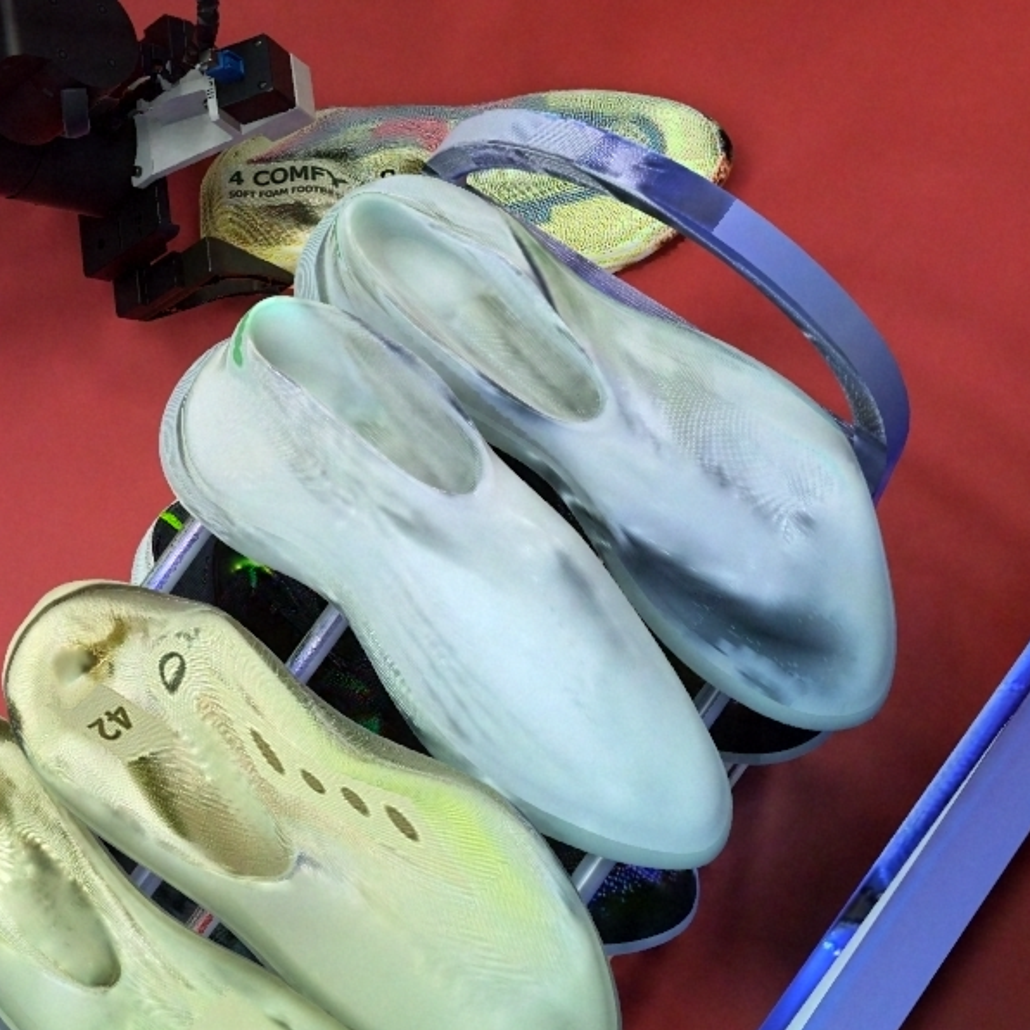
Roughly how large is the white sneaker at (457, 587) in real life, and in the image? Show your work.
Actual span ~ 26.2 cm
Edges: (215, 345), (720, 850)
Span in the image = sqrt((720 - 215)**2 + (850 - 345)**2) = 714 px
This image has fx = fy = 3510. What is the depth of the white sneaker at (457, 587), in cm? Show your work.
Distance from the camera = focal length * actual span / span in the image = 3510 * 26.2 / 714 = 128.8 cm
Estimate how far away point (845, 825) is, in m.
1.679
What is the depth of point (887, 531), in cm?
172.0
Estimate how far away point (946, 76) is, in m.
1.789
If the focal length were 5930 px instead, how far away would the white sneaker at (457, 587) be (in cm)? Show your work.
Distance from the camera = focal length * actual span / span in the image = 5930 * 26.2 / 714 = 217.6 cm
